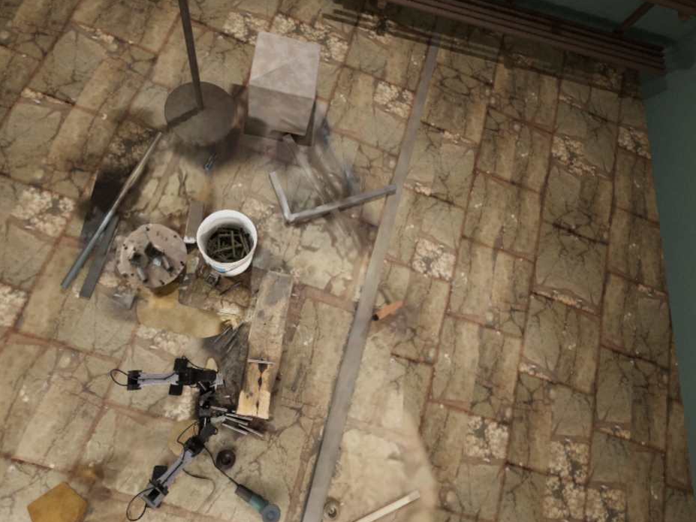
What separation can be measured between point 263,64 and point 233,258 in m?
1.177

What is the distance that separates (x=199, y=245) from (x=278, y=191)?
2.434 feet

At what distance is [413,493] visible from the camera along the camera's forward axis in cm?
244.8

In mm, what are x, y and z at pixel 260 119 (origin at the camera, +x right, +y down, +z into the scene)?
(-590, -945, 2728)

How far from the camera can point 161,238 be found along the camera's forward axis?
238.6 cm

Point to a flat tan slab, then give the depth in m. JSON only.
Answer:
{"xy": [208, 323], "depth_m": 2.421}

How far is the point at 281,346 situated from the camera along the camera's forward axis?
2367 mm

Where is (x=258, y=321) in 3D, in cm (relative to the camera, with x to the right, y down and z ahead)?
(-51.7, 35.0, 235.4)

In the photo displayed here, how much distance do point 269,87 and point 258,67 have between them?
143 mm

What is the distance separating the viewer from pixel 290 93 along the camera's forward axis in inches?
96.80

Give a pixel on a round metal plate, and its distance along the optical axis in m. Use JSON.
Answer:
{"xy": [160, 250], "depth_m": 2.331}

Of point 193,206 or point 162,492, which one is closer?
point 162,492

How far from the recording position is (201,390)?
2070mm

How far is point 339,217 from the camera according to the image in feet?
9.036

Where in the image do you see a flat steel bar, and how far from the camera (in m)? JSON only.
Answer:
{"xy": [116, 217], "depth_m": 2.430}

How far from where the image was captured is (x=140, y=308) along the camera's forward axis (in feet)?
7.712

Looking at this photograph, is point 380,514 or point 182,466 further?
point 380,514

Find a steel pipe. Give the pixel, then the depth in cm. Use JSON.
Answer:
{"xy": [90, 246], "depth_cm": 232.5}

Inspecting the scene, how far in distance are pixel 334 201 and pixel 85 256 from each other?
1527mm

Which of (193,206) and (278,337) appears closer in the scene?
(278,337)

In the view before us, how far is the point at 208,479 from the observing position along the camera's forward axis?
2218mm

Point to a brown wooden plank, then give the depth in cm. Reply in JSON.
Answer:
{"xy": [275, 327], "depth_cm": 237.2}
